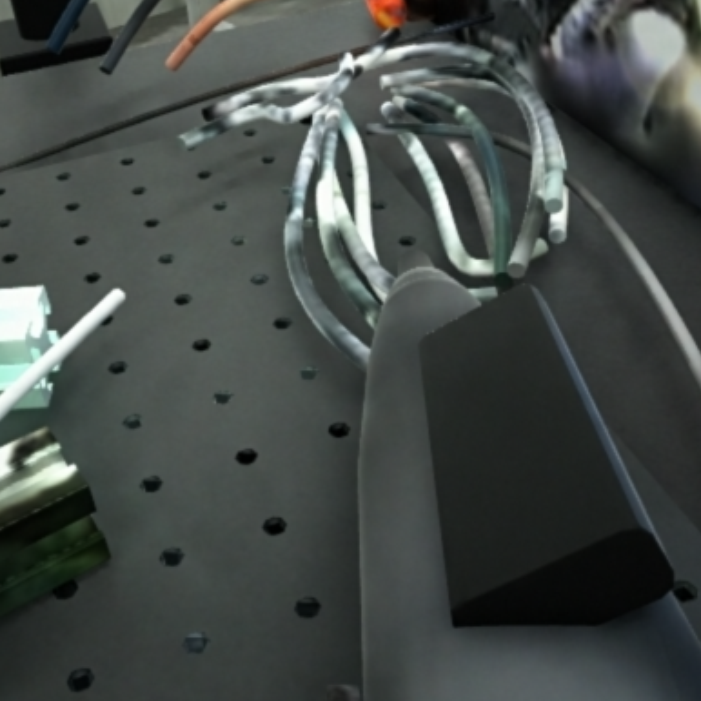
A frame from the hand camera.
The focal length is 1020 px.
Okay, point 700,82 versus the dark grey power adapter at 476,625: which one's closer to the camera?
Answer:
dark grey power adapter at 476,625
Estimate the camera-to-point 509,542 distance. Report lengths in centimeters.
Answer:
13.8
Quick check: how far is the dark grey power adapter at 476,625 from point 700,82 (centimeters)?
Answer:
25.4
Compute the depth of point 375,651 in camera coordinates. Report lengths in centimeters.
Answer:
13.8
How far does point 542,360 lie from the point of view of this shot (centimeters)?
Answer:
17.8
